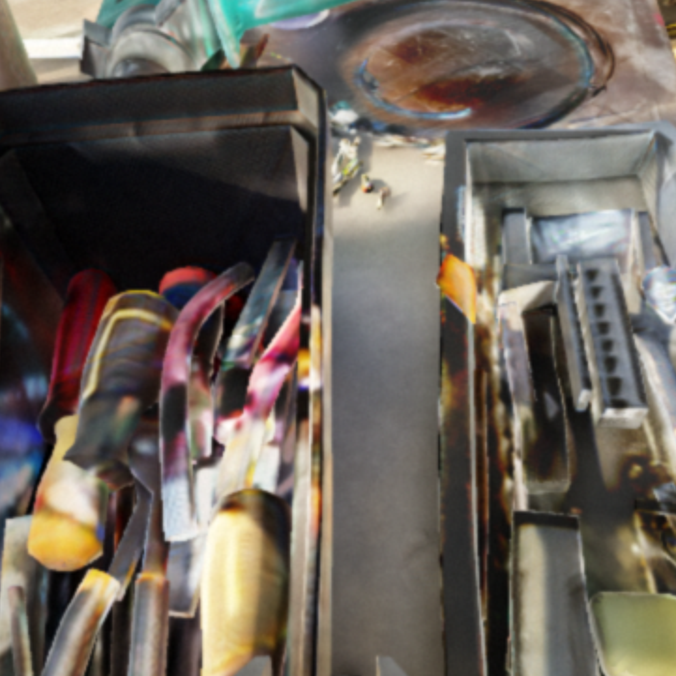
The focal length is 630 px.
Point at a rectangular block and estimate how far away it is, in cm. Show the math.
Location: (545, 611)
Edges: (509, 630), (591, 629)
Span in pixels = √((591 - 509)² + (630 - 629)²) = 82 px
Actual span ≈ 2.5 cm
Distance from the camera = focal length × actual span / span in pixels = 630 × 2.5 / 82 = 19.2 cm
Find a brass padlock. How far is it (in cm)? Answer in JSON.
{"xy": [630, 628], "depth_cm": 18.9}
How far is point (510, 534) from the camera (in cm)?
22.4
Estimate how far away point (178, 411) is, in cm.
20.2
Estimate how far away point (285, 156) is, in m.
0.248
